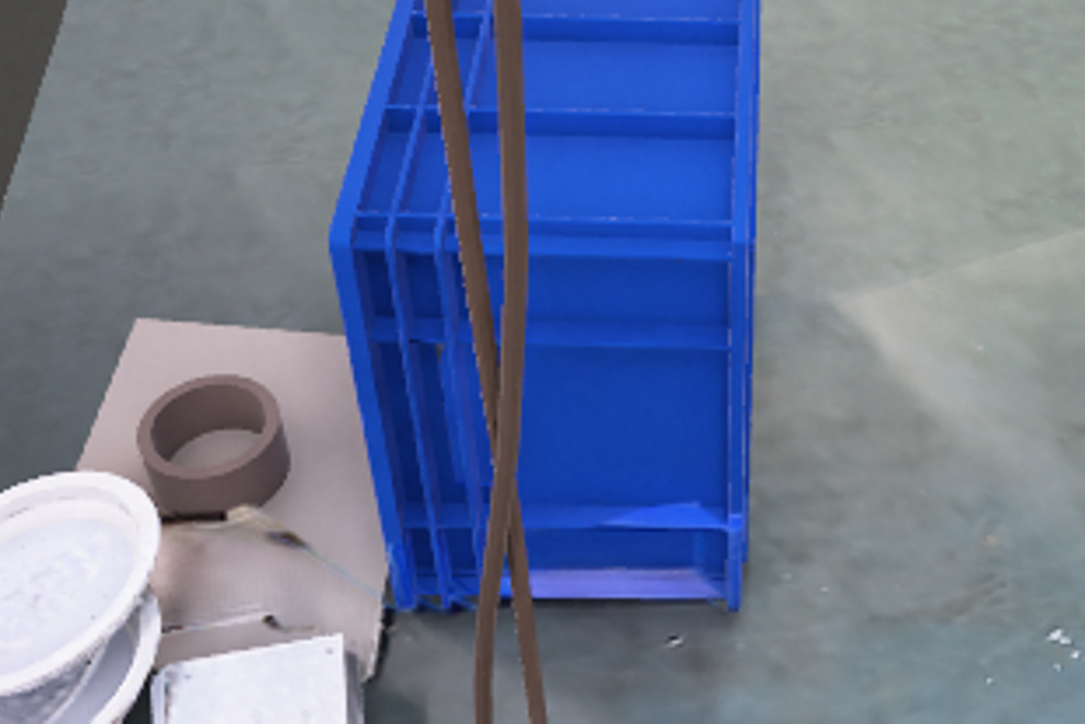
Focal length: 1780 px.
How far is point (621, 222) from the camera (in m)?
0.952
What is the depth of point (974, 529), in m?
1.208
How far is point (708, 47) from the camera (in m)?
1.101
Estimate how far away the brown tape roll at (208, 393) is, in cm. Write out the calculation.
True span ~ 10.5 cm
Edges: (196, 378), (231, 520)
Span in the image = sqrt((231 - 196)**2 + (520 - 378)**2) = 146 px
Distance from the camera = focal length * true span / span in the image = 1780 * 10.5 / 146 = 128.0 cm
